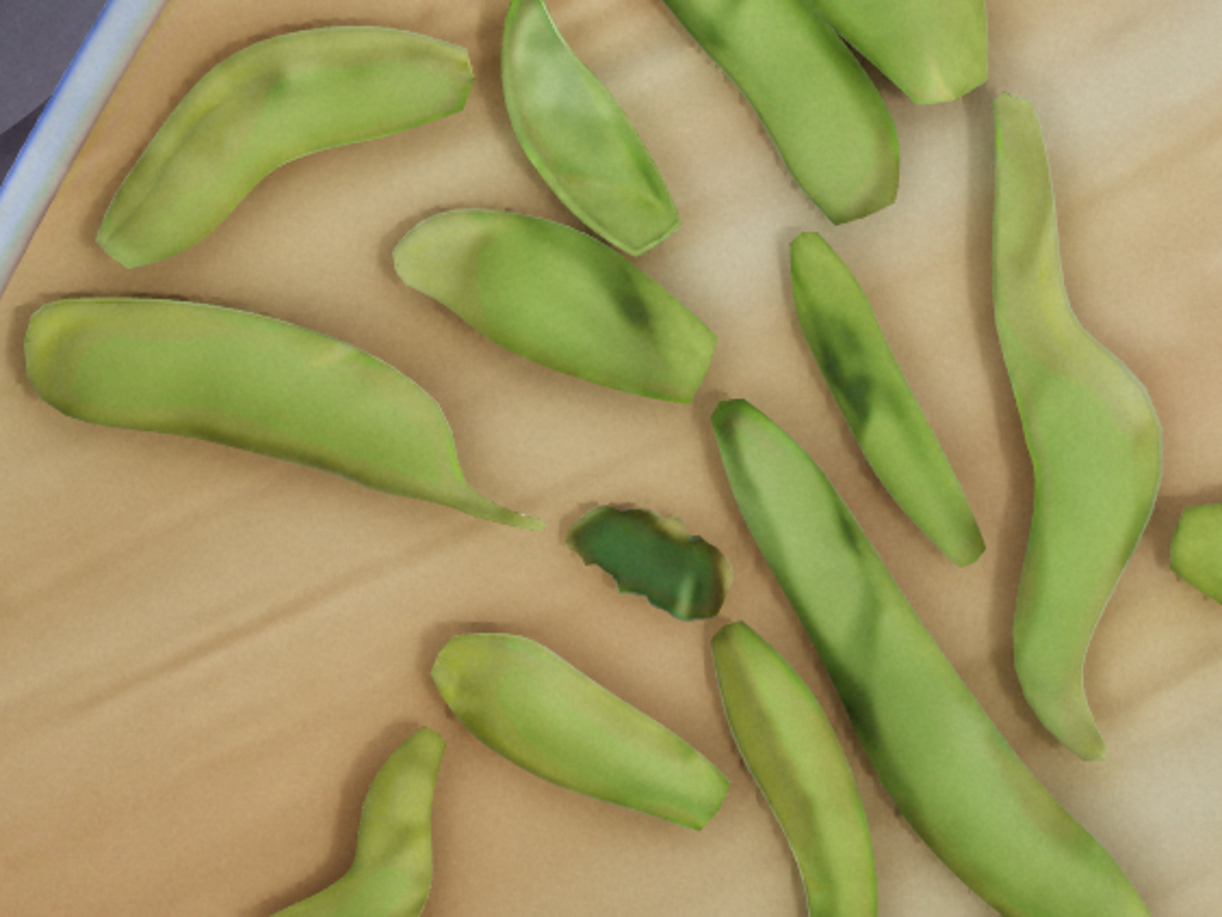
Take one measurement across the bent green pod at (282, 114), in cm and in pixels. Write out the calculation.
Physical span: about 4.6 cm
Edges: (112, 199), (434, 39)
Span in the image = sqrt((434 - 112)^2 + (199 - 39)^2) = 360 px
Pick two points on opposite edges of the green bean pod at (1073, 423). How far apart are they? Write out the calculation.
Physical span: about 1.8 cm
Edges: (1022, 427), (1158, 419)
Span in the image = sqrt((1158 - 1022)^2 + (427 - 419)^2) = 136 px
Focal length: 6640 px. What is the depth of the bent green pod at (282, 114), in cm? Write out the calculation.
Depth = focal length * physical span / span in the image = 6640 * 4.6 / 360 = 84.8 cm
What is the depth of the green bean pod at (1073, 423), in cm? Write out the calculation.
Depth = focal length * physical span / span in the image = 6640 * 1.8 / 136 = 87.9 cm
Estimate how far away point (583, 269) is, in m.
0.837
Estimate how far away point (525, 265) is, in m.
0.836
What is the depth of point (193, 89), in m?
0.845
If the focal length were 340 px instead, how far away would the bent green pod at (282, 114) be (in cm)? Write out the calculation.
Depth = focal length * physical span / span in the image = 340 * 4.6 / 360 = 4.3 cm
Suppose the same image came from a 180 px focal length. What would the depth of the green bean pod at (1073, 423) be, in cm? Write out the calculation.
Depth = focal length * physical span / span in the image = 180 * 1.8 / 136 = 2.4 cm
